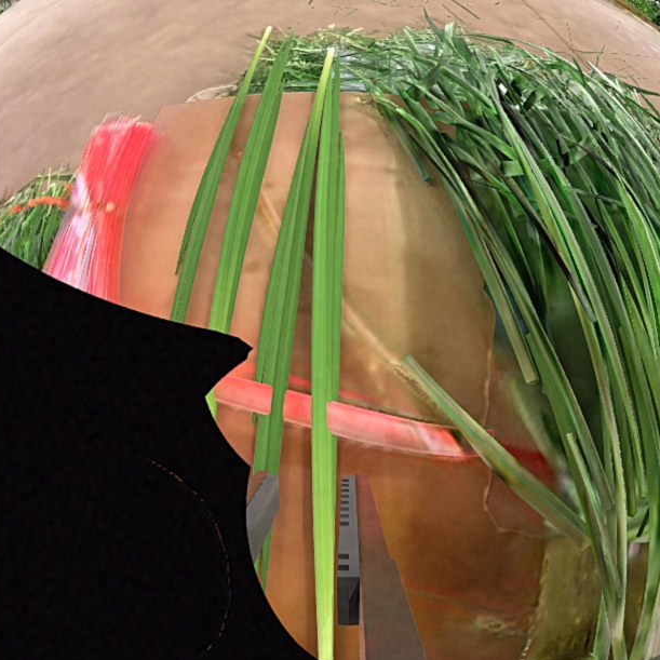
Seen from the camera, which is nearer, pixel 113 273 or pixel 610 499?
pixel 610 499

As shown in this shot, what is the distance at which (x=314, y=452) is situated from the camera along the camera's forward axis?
0.468ft

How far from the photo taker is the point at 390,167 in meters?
0.199

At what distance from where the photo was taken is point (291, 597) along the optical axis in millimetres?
124

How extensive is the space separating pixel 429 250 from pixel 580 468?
4.77 inches

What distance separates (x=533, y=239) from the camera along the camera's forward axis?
5.92 inches

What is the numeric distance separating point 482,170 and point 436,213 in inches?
1.35

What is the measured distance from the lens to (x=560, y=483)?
116 millimetres

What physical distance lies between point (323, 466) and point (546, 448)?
0.088 meters

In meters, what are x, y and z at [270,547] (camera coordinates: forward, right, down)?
(0.133, -0.024, 0.087)

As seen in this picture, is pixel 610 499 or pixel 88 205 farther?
pixel 88 205

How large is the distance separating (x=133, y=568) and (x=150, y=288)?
18.6 centimetres

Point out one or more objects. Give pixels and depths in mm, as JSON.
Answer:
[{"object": "long thin green leaf", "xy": [223, 146], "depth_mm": 208}, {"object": "red plastic ties", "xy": [106, 148], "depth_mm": 191}]

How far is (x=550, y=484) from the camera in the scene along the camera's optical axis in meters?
0.118

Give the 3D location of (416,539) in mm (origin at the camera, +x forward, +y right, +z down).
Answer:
(131, 33, 84)

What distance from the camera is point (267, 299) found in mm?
170

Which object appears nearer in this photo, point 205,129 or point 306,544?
point 306,544

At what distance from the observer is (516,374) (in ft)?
0.474
